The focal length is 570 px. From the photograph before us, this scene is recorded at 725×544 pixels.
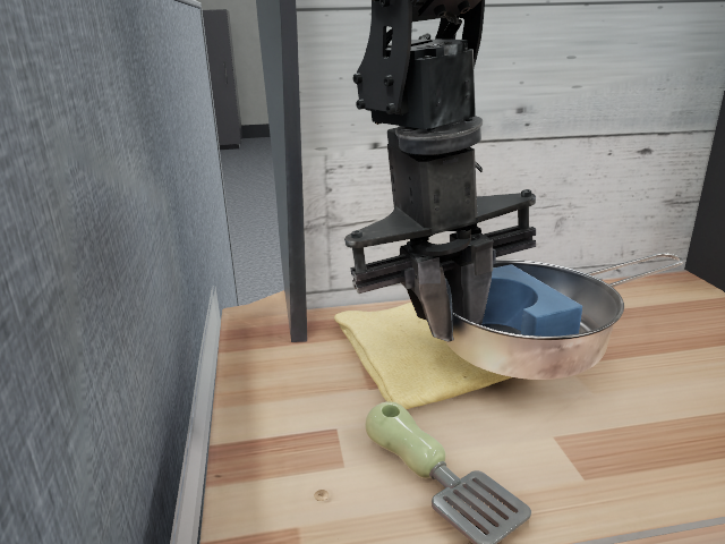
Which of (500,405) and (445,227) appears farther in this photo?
(500,405)

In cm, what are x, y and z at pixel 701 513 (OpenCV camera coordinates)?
(14.7, 10.5, 24.6)

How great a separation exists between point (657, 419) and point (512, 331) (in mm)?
88

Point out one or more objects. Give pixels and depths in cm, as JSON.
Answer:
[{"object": "silver metal pan", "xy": [495, 347], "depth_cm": 28.1}]

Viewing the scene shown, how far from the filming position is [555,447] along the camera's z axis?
28.6 cm

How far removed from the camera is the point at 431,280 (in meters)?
0.277

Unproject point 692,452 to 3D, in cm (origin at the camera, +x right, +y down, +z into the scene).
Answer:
(16.4, 8.9, 28.0)

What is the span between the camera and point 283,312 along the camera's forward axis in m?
0.428

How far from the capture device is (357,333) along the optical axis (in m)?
0.377

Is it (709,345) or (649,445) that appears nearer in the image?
(649,445)

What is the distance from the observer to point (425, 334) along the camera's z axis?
0.378 meters

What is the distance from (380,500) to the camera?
0.844 feet

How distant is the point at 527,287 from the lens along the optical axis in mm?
313

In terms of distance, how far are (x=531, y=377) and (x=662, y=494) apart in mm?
75

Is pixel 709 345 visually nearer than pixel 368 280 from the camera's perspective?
No

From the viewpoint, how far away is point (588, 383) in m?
0.335

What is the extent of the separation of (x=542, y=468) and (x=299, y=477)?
11.7 cm

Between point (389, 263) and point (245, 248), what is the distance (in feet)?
6.562
